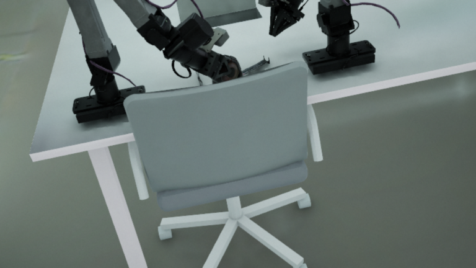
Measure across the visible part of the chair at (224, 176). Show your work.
Actual span ≈ 50.3 cm
Edge pixels: (137, 191), (305, 163)
Span in the image = √((305 − 137)² + (191 − 163)²) = 170 px
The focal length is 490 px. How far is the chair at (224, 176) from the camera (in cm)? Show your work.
Depth = focal length × actual span / span in the image = 490 × 50.3 / 170 = 145.0 cm
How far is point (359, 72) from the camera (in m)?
1.389
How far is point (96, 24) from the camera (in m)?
1.216
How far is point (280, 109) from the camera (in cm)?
127.0
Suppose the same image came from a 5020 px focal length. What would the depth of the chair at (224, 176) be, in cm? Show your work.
Depth = focal length × actual span / span in the image = 5020 × 50.3 / 170 = 1485.3 cm
